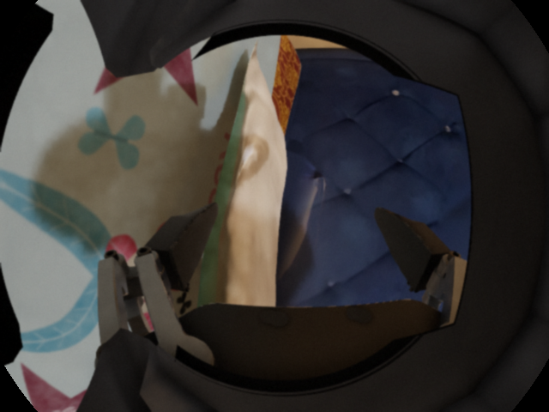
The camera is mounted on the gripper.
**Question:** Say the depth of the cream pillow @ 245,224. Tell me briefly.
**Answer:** Depth: 204 millimetres.

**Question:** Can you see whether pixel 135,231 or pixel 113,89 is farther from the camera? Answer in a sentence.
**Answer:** I'd go with pixel 135,231.

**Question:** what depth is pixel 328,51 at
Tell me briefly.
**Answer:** Depth: 803 millimetres.

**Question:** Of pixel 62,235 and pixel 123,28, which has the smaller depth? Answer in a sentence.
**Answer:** It's pixel 123,28.

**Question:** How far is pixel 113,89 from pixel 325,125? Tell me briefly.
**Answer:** Around 675 millimetres.

